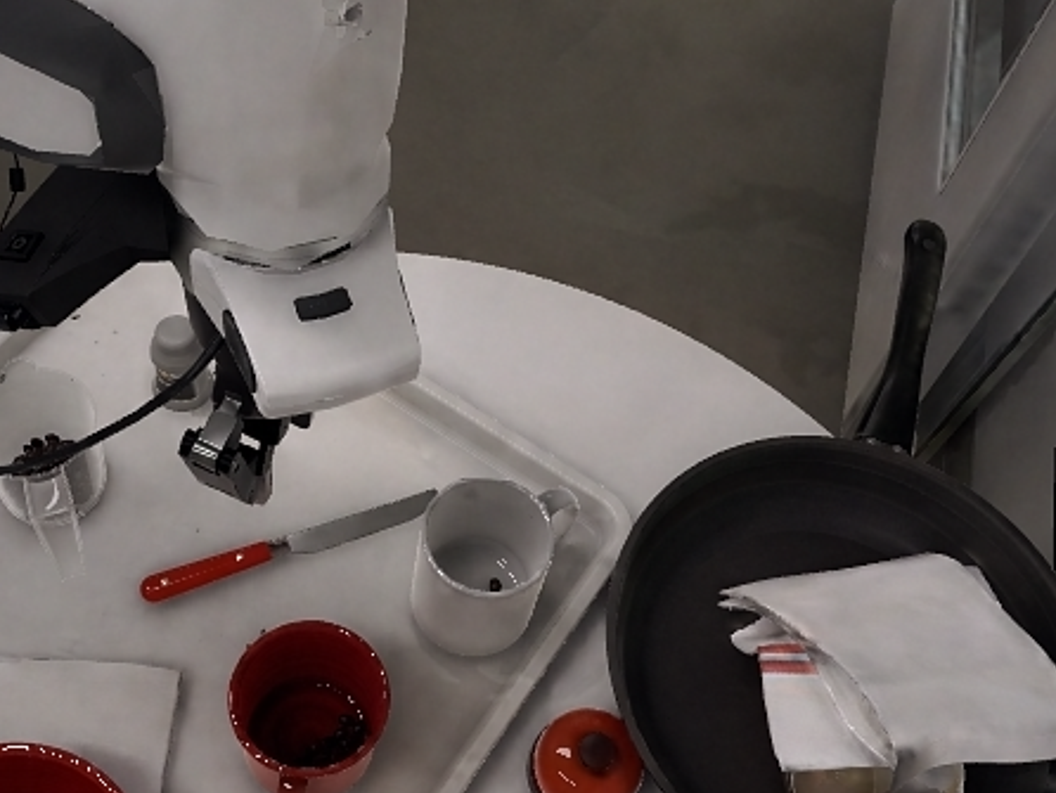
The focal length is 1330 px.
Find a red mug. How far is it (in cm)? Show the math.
Position in the image: (285, 694)
Endpoints: (280, 625), (345, 792)
Span in pixels = sqrt((345 - 280)^2 + (792 - 625)^2) = 179 px
Actual span ≈ 10.8 cm
Depth = focal length * actual span / span in pixels = 1330 * 10.8 / 179 = 80.2 cm
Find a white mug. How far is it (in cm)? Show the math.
Position in the image: (460, 519)
Endpoints: (419, 530), (542, 585)
Span in pixels = sqrt((542 - 419)^2 + (585 - 530)^2) = 135 px
Actual span ≈ 8.1 cm
Depth = focal length * actual span / span in pixels = 1330 * 8.1 / 135 = 79.8 cm
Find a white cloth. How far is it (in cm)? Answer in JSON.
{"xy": [836, 680], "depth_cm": 77.8}
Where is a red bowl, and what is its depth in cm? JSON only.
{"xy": [43, 772], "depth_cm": 75.5}
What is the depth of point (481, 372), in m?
0.989
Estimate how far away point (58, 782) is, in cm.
75.7
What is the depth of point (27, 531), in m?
0.882
